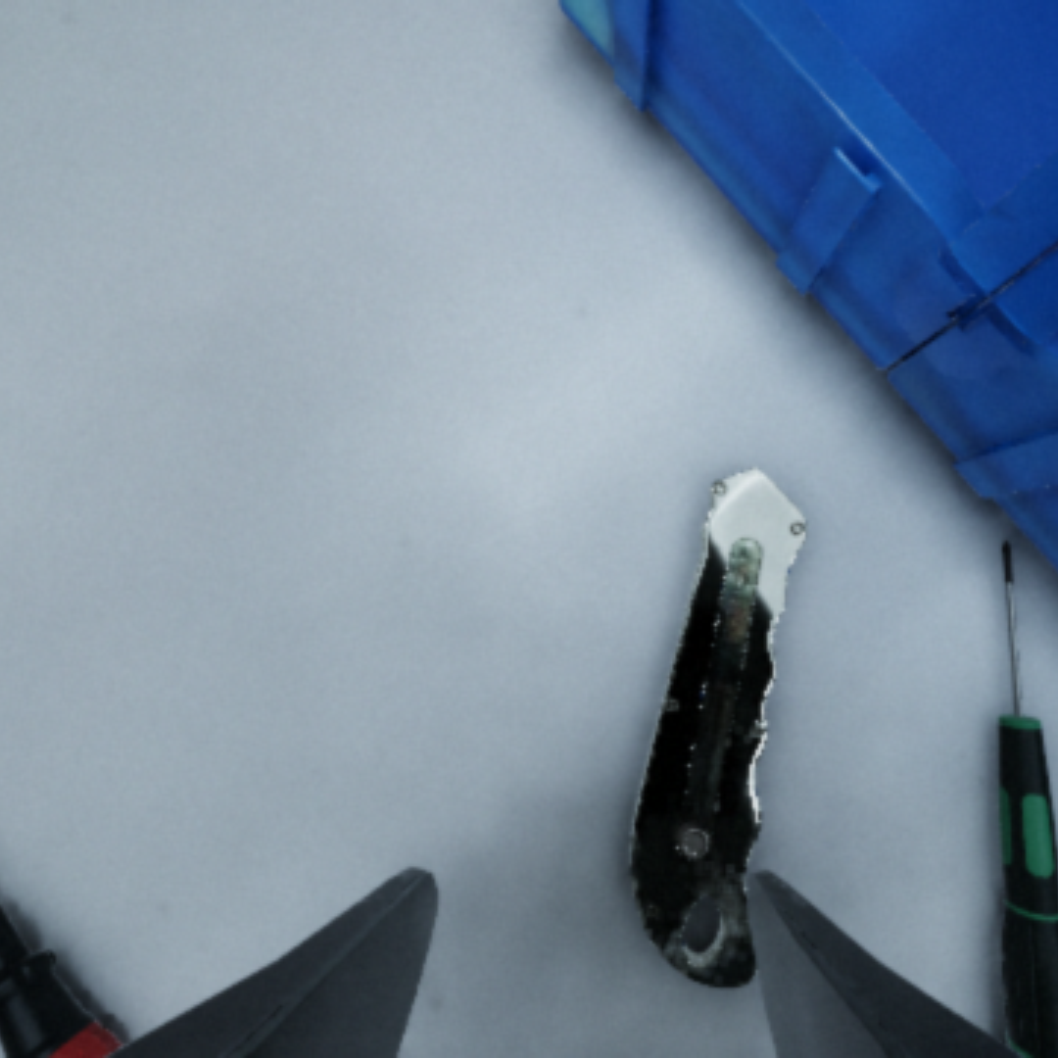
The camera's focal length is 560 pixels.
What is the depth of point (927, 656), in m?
0.165
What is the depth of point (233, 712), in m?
0.167
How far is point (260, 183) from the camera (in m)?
0.177
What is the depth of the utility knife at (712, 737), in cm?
15.4
